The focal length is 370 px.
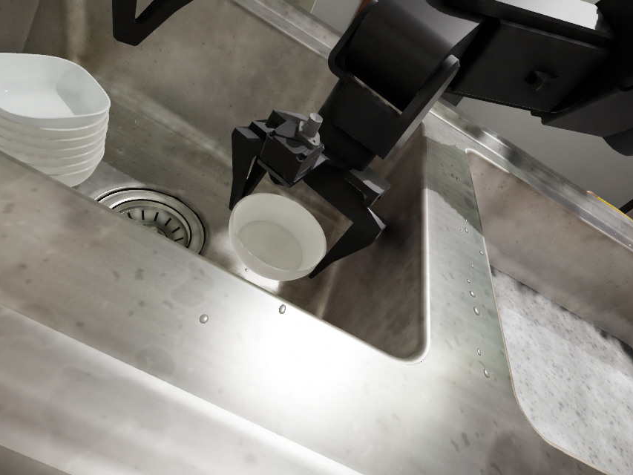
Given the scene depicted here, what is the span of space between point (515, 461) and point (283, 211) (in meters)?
0.274

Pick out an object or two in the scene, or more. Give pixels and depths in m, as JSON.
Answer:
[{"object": "sink basin", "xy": [620, 275], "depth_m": 0.456}, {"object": "nested white bowl", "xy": [76, 142], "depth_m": 0.306}]

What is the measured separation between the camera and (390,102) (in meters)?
0.266

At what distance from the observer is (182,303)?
0.437ft

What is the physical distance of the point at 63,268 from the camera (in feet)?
0.401

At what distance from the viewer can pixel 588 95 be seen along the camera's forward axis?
302mm

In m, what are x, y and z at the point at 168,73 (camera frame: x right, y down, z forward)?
(-0.171, -0.190, 0.427)

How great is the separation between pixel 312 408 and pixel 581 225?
438 mm

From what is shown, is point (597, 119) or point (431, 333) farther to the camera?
point (597, 119)

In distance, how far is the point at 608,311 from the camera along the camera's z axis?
0.493 m

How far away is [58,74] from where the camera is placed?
33.5cm

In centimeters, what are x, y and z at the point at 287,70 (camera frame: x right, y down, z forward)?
(-3.1, -17.9, 39.5)

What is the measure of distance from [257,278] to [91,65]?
0.328 metres

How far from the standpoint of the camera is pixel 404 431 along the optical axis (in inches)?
5.52

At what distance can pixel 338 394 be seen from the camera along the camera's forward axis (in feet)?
0.452

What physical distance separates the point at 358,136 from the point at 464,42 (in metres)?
0.101

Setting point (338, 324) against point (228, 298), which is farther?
point (338, 324)
